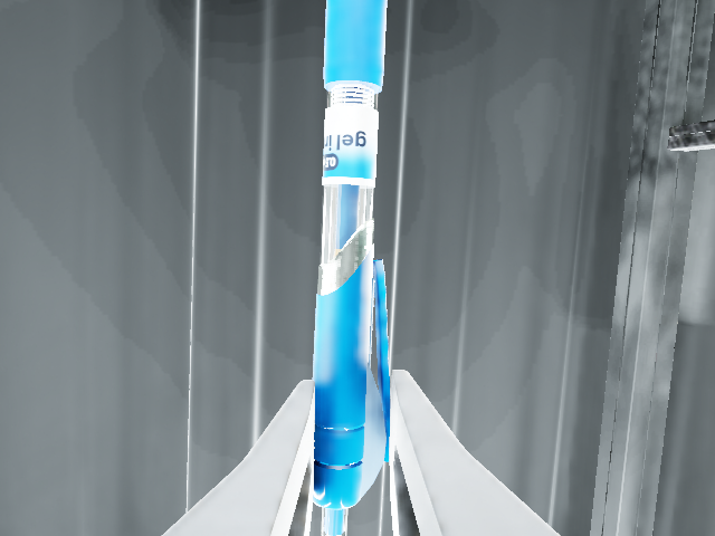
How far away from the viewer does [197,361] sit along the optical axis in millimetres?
1059

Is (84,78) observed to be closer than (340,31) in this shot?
No

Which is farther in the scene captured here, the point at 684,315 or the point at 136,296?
the point at 136,296

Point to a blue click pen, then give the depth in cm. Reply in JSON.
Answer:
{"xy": [360, 453], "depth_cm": 10.9}

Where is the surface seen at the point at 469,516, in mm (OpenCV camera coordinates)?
(13, 28, 61)

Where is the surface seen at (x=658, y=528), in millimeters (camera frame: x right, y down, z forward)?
(598, 518, 1053)

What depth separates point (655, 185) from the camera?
37.47 inches

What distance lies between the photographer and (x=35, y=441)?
1.124 meters

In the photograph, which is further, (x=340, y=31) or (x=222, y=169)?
(x=222, y=169)

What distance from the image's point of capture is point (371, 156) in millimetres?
104

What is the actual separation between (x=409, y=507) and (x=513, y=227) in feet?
3.547

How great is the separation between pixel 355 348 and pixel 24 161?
1.170 m

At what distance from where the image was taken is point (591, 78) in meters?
1.063

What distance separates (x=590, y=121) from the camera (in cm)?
107.6

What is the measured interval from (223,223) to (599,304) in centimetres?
78.9

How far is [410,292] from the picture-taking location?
1.073 m

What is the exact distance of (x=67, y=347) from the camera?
1.129 metres

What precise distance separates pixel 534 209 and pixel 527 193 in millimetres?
36
